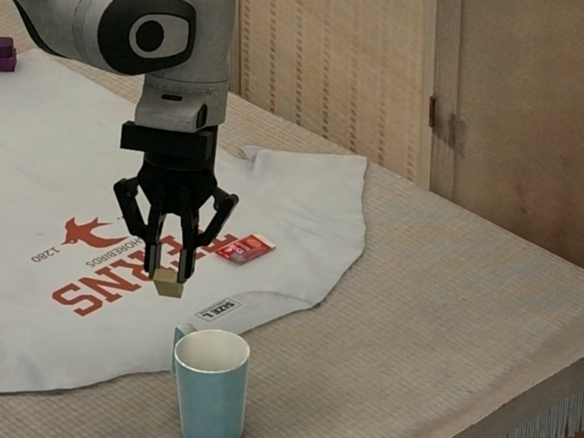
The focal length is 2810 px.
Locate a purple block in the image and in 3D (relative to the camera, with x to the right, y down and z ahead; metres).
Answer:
(5, 59), at (-0.369, -0.205, 3.622)

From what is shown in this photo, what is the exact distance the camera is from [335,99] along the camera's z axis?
3628 millimetres

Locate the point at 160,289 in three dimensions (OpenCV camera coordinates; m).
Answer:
(-0.139, 0.074, 2.969)

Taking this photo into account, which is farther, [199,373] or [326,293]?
[326,293]

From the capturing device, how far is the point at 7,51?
3.618 meters

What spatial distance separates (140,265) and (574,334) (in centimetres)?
50.7

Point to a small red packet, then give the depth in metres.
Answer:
(258, 244), 3.278 metres

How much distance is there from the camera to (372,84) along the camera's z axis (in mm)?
3527

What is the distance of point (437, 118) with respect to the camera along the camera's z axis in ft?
11.171

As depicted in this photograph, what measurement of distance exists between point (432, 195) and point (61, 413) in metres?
0.617

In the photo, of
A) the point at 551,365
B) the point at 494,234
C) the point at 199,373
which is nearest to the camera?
the point at 199,373

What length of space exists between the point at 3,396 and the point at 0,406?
0.017 metres

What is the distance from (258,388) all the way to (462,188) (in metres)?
0.529

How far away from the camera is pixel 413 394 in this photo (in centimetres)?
304.1

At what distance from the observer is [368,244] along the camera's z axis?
10.817 ft

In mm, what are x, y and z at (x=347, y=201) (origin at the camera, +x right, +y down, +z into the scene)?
(67, -21, 3373)

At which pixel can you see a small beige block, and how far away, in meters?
(173, 289), 2.961 meters

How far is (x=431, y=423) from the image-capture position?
2996 mm

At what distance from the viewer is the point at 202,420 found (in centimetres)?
292.9

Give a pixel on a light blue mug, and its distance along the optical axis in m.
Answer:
[227, 354], 2.964 m

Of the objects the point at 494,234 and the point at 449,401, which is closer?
the point at 449,401
